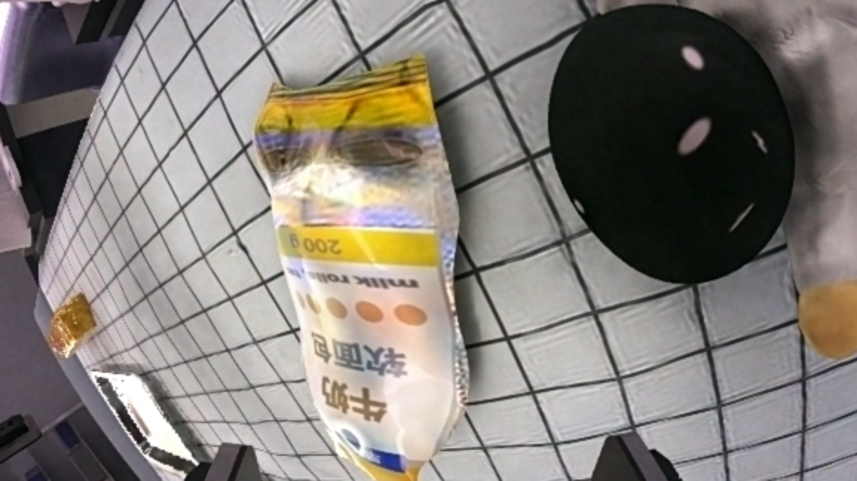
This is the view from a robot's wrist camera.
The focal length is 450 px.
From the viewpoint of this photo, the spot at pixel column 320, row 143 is 17.8 centimeters away.
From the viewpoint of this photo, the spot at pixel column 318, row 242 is 17.4 centimeters away.
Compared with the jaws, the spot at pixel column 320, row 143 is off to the left.
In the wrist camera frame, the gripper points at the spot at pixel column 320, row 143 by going up.
